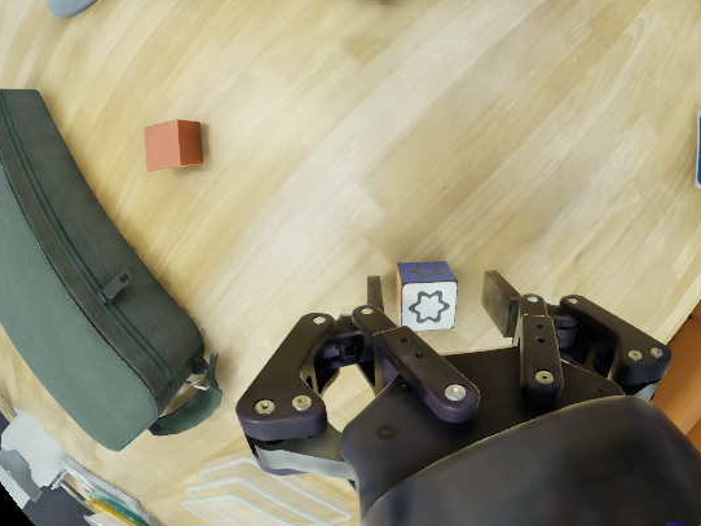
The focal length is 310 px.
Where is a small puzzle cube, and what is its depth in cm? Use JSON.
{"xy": [422, 287], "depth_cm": 15.4}
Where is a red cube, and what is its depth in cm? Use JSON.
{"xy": [161, 144], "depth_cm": 13.9}
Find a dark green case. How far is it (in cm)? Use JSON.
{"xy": [61, 228], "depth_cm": 12.5}
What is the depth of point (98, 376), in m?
0.121
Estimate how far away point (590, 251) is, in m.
0.184
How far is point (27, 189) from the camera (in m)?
0.108
